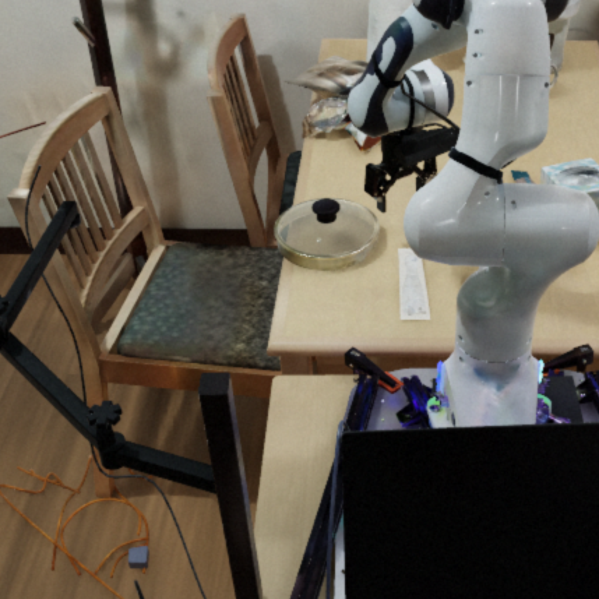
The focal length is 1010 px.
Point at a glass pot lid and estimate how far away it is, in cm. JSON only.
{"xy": [305, 239], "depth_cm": 191.7}
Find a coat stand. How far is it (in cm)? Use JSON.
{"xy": [98, 46], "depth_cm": 249.8}
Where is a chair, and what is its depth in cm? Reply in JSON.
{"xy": [228, 97], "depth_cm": 251.2}
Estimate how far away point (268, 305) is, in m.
2.31
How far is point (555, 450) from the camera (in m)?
1.09
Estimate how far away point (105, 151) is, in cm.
302.0
